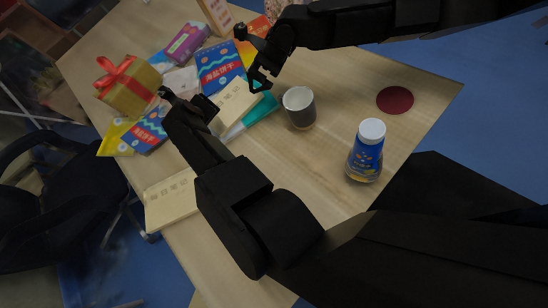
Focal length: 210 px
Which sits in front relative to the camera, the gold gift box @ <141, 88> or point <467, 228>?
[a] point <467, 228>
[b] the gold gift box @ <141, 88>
a
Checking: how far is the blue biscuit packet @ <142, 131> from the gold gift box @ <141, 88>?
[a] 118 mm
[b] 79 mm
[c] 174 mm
c
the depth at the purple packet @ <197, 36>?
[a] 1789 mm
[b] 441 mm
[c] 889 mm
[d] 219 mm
c
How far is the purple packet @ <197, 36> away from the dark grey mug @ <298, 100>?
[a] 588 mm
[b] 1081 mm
a
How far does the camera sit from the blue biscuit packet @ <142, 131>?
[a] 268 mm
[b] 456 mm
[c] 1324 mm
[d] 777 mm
d
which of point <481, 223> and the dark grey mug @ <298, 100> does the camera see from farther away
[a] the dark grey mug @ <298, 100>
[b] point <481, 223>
a
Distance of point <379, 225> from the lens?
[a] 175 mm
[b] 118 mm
a
